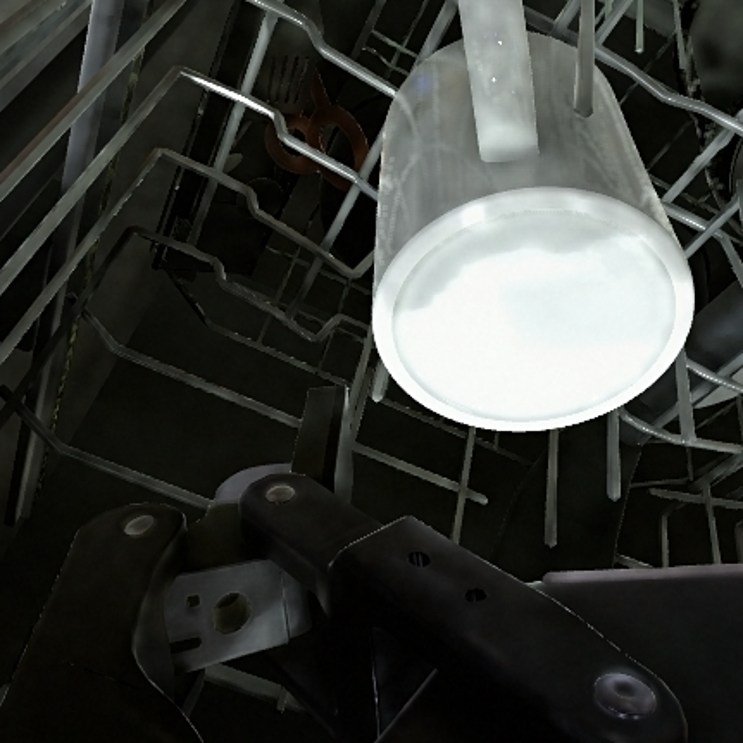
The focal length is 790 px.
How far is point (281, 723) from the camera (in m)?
0.736
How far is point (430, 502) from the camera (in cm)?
94.5
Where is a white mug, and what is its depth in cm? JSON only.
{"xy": [545, 292], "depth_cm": 19.4}
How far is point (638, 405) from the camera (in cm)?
35.0
